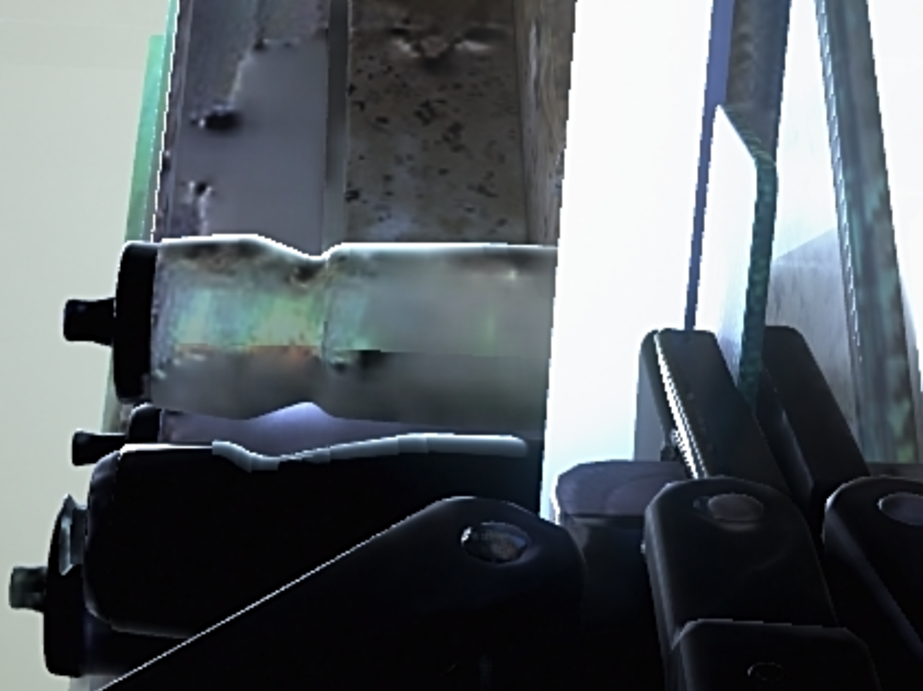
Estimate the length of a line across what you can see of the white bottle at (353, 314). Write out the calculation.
Actual size ≈ 7.8 cm
Edges: (349, 419), (356, 242)
Size in the image = √((356 - 349)² + (419 - 242)²) = 177 px
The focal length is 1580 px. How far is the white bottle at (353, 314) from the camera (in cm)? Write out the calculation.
Depth = focal length · actual size / size in the image = 1580 · 7.8 / 177 = 69.6 cm
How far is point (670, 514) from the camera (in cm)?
12.2
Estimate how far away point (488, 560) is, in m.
0.114
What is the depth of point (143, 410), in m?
0.743
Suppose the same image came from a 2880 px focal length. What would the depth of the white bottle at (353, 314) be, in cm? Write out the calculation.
Depth = focal length · actual size / size in the image = 2880 · 7.8 / 177 = 126.9 cm
